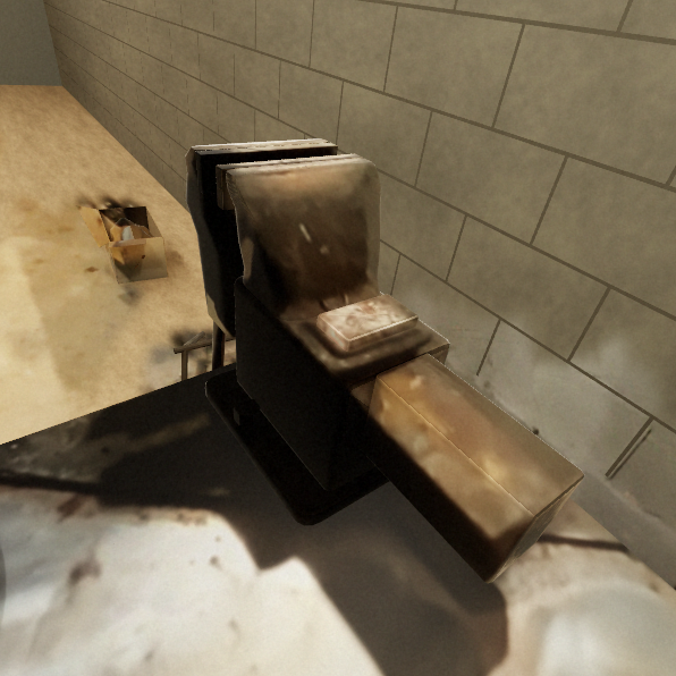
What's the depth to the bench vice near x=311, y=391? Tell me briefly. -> The distance between the lens and the bench vice near x=311, y=391 is 9.7 inches.
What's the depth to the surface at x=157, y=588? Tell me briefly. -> The distance between the lens and the surface at x=157, y=588 is 8.9 inches.
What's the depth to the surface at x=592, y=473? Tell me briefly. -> The distance between the lens and the surface at x=592, y=473 is 42.4 inches.
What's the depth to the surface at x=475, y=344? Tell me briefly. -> The distance between the lens and the surface at x=475, y=344 is 50.3 inches.
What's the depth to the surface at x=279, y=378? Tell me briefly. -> The distance between the lens and the surface at x=279, y=378 is 10.8 inches.
